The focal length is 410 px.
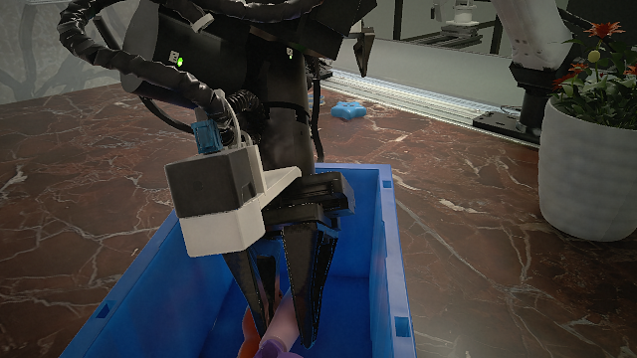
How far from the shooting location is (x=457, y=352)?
308mm

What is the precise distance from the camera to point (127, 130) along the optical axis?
2.389 ft

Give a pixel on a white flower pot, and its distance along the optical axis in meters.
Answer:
(606,147), 0.362 meters

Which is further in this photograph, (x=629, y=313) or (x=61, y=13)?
(x=629, y=313)

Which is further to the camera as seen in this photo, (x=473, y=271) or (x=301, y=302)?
(x=473, y=271)

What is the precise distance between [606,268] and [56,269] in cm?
52.1

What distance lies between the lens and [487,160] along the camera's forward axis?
1.954 ft

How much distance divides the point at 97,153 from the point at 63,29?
1.730 ft

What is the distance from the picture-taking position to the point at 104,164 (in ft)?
1.99

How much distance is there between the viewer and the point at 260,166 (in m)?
0.21

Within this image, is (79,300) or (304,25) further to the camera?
(79,300)

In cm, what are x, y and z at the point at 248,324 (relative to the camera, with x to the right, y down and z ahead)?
(-4.9, 10.2, 28.8)

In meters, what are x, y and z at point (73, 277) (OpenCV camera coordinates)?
(-0.230, 0.093, 0.388)

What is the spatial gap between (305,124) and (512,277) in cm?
24.3

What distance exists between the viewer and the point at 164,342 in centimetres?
24.7

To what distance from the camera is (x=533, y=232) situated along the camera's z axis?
1.443 ft

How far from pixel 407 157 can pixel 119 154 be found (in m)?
0.44

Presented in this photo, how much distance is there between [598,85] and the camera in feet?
1.16

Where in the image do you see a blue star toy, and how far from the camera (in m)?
(345, 108), 0.751 m
